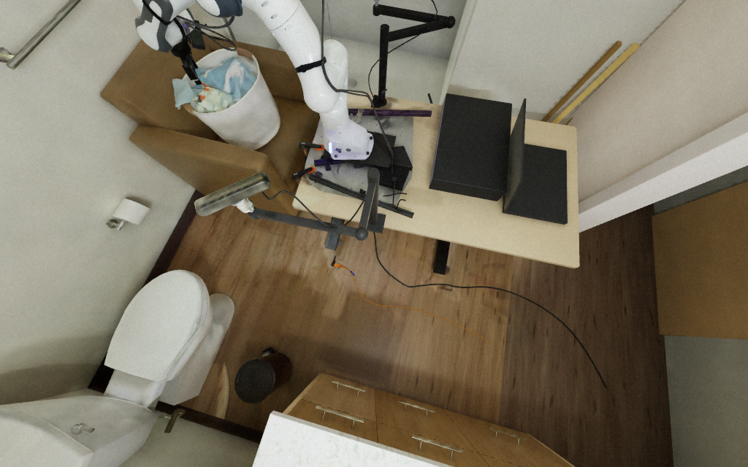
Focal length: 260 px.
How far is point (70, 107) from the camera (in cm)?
108.4
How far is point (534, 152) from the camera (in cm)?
116.7
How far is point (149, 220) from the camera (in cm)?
155.9
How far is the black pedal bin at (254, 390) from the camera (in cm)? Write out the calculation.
Real size ≈ 33.5 cm
Opposite edges: (237, 395), (287, 356)
Size in the image = √((287 - 237)² + (395 - 356)²) = 63 px
Depth = focal length · real size / size in the image = 260 · 33.5 / 63 = 138.3 cm
